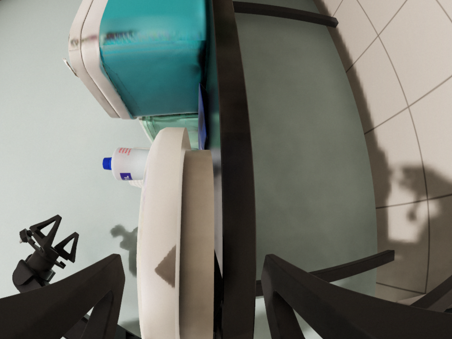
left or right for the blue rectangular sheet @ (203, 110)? right
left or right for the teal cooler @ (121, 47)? left
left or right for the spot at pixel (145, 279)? left
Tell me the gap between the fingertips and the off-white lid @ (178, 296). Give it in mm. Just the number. 32
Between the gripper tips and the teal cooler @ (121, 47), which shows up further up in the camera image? the teal cooler @ (121, 47)
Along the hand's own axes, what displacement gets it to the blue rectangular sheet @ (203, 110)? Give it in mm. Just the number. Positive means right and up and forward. (13, 44, 235)
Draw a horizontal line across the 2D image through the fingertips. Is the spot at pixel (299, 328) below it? yes
